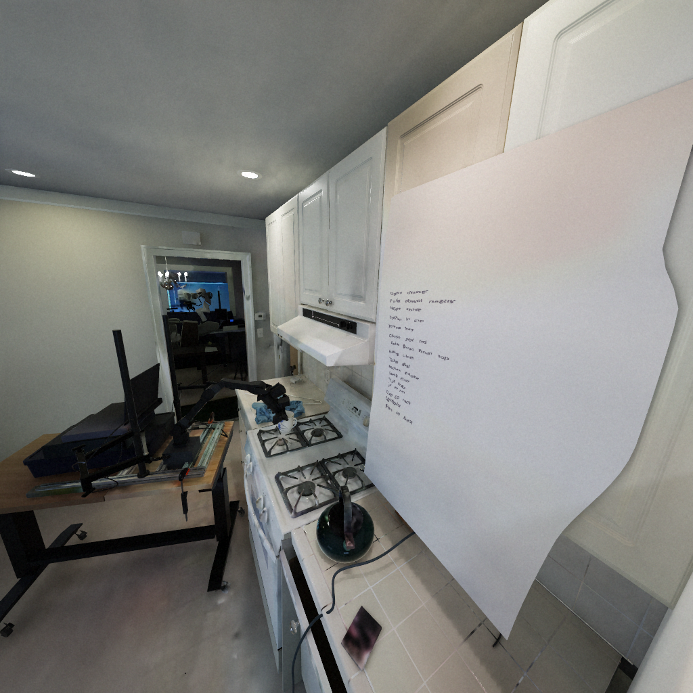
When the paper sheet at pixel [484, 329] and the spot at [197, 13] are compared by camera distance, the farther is the spot at [197, 13].
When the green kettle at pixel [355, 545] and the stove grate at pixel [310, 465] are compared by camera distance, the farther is the stove grate.
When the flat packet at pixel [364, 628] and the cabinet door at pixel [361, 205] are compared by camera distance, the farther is the cabinet door.
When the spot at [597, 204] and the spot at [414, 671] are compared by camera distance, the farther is the spot at [414, 671].
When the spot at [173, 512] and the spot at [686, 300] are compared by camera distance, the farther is the spot at [173, 512].
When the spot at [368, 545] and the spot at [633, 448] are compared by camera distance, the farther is the spot at [368, 545].
